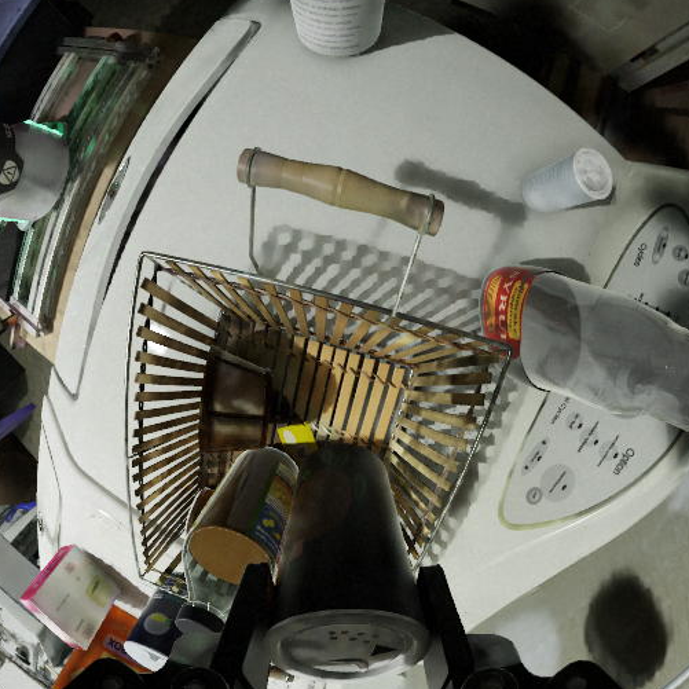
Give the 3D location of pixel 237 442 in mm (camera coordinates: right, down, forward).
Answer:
(-81, 74, 243)

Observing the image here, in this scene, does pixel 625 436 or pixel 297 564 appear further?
pixel 625 436

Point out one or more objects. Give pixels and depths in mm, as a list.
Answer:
- black small can (358,625): 58 mm
- dark brown container (223,416): 229 mm
- basket (361,187): 152 mm
- white appliance (215,47): 275 mm

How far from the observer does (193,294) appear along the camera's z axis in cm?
29.6

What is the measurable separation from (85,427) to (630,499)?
567 mm

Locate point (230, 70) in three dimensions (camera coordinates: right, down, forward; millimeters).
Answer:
(-117, -279, 255)

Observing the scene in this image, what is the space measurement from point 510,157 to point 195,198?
0.991ft

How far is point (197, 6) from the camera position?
3.030 feet

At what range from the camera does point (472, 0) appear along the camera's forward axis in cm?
75.7

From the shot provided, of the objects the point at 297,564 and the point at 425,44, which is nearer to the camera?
the point at 297,564

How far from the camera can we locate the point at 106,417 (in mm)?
323

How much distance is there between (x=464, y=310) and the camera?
295 mm

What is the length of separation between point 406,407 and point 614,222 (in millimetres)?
295

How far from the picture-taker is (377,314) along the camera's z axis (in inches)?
7.93

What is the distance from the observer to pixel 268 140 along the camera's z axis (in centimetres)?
26.8

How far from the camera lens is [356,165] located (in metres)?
0.272

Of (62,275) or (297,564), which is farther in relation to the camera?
(62,275)

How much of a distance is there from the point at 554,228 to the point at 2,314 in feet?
3.029
